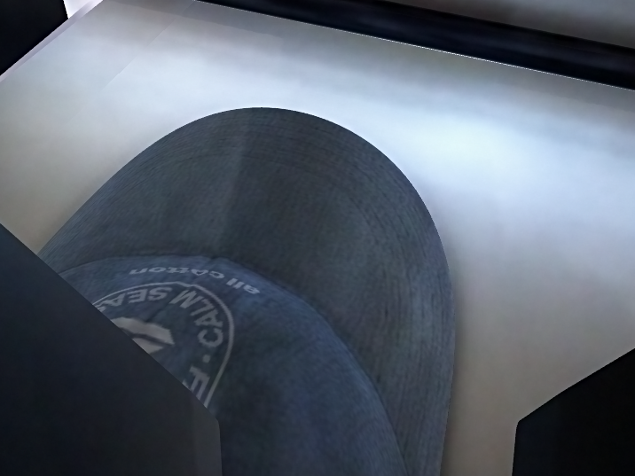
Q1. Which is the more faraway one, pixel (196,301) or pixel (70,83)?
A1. I think pixel (70,83).

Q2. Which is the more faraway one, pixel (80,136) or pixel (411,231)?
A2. I think pixel (80,136).

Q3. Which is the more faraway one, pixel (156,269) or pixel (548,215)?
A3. I think pixel (548,215).

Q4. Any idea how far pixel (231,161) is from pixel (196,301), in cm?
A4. Estimated: 7.8 cm.

